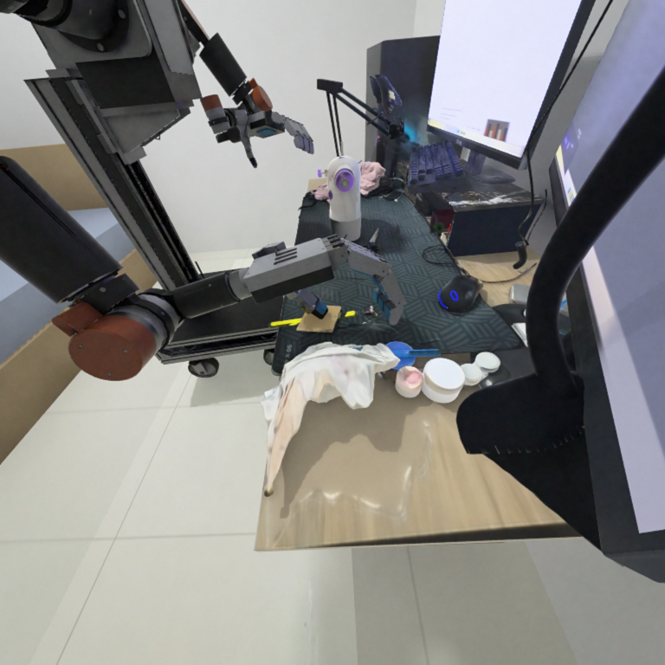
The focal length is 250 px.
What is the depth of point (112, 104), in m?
0.601
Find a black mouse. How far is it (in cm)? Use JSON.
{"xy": [461, 300], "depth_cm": 45.9}
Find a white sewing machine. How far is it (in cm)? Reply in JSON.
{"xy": [350, 216], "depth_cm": 66.0}
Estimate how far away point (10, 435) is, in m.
1.115
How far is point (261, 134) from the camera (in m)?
0.891
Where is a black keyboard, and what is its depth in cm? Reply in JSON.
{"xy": [442, 163], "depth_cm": 64.7}
